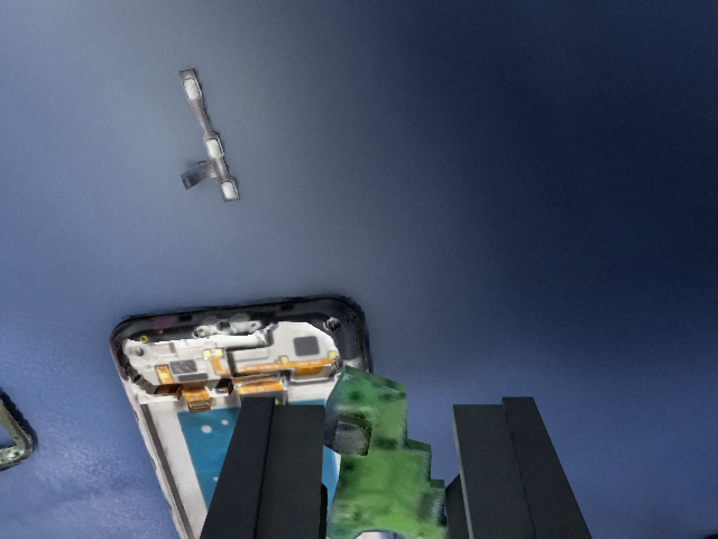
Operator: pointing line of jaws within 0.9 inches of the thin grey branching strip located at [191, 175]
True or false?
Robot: False
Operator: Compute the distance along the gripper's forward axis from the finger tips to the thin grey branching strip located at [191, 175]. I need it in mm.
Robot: The remaining forward travel before the fingers are even with the thin grey branching strip located at [191, 175] is 87 millimeters.
